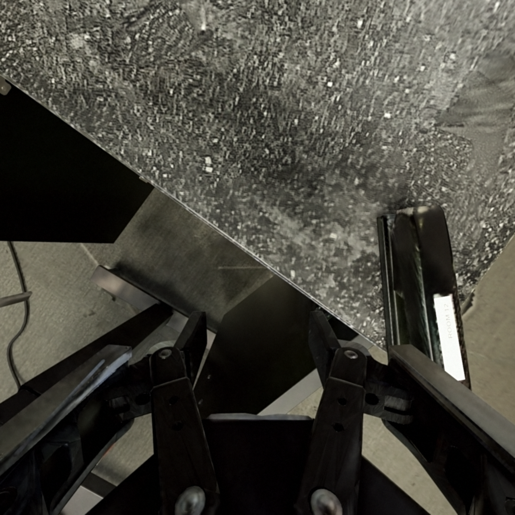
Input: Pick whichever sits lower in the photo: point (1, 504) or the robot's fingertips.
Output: point (1, 504)
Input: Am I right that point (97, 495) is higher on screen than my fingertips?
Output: no
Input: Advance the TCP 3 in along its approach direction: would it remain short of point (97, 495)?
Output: no
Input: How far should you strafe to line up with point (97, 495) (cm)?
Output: left by 16.5 cm
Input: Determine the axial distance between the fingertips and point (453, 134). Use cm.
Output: 10.0 cm
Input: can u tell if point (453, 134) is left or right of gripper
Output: right
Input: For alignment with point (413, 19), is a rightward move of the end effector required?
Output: yes
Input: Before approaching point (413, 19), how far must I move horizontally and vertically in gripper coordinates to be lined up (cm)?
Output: right by 13.2 cm and up by 21.8 cm
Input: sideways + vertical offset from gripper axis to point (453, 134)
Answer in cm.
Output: right by 17.0 cm and up by 12.4 cm
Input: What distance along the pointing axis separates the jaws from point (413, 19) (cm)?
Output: 11.9 cm
